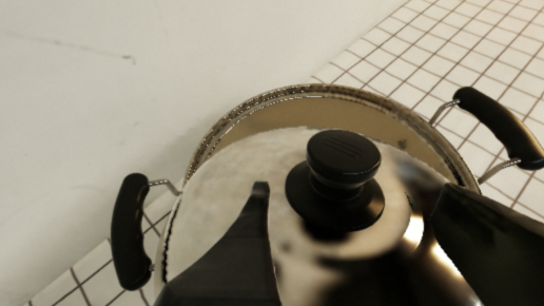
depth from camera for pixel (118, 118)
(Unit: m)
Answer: 0.242
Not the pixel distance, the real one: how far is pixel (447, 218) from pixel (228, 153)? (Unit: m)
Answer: 0.134
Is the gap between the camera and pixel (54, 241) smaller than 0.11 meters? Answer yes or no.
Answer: No
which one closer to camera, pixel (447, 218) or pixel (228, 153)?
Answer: pixel (447, 218)
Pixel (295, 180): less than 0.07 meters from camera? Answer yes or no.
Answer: No
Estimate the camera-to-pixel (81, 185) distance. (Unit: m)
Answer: 0.255
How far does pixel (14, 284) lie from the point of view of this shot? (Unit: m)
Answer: 0.264
